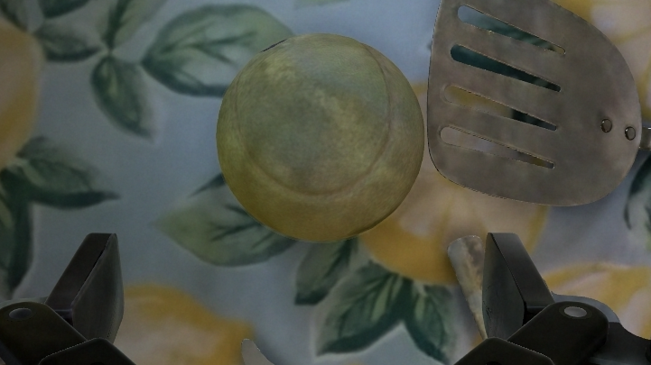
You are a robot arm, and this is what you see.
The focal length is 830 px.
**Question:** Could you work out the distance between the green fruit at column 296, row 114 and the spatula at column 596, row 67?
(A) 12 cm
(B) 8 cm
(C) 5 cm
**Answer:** (A)

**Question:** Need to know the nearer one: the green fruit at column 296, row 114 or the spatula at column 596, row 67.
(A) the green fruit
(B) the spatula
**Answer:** (A)

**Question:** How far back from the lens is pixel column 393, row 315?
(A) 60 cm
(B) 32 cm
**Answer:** (B)

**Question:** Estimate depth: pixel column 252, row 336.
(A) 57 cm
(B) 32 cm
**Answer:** (B)

